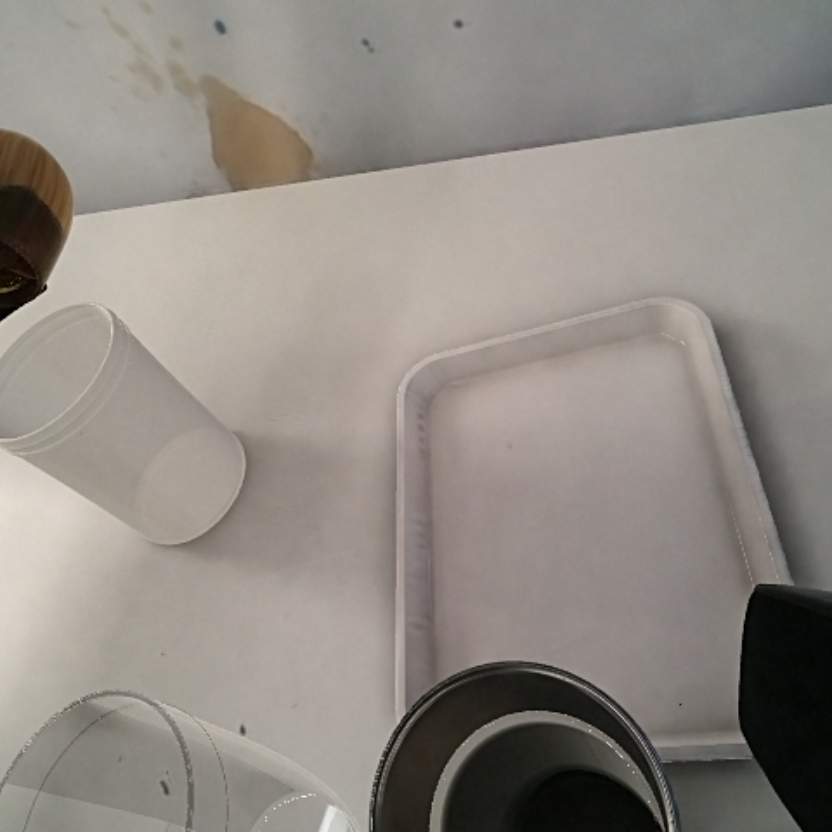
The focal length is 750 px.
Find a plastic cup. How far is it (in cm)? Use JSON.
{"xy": [188, 475], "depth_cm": 46.1}
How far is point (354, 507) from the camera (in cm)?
45.6
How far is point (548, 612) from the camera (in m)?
0.367
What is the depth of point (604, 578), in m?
0.365
